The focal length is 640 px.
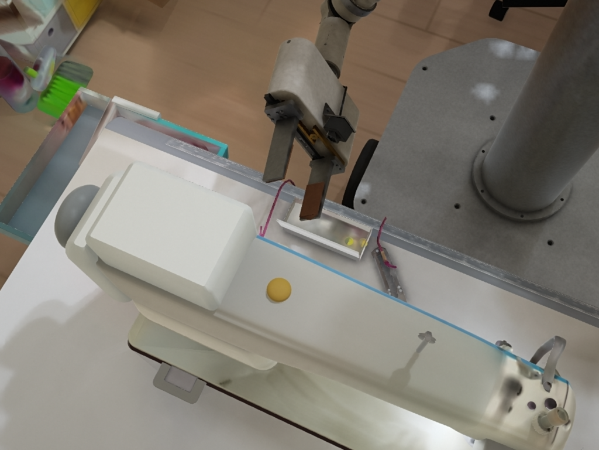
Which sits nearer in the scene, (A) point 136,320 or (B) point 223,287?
(B) point 223,287

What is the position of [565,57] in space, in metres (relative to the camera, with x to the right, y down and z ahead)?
(0.361, -0.226, 0.869)

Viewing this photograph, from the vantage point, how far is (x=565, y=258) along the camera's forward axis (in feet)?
3.99

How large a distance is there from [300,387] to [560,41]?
0.58m

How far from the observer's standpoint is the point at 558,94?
3.020 ft

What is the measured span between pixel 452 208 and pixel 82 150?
2.348 ft

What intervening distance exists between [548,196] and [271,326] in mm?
778

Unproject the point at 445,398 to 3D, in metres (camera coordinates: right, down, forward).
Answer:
(0.129, 0.153, 0.568)

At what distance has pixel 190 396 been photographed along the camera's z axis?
786 mm

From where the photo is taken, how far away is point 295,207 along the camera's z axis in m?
0.87

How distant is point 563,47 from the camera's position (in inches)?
34.12

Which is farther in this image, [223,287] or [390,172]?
[390,172]

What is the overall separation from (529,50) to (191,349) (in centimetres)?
102.0

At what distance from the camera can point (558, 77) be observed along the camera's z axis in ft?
2.96

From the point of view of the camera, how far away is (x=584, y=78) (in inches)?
33.96

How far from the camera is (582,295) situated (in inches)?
46.80

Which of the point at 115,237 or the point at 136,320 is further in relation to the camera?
the point at 136,320
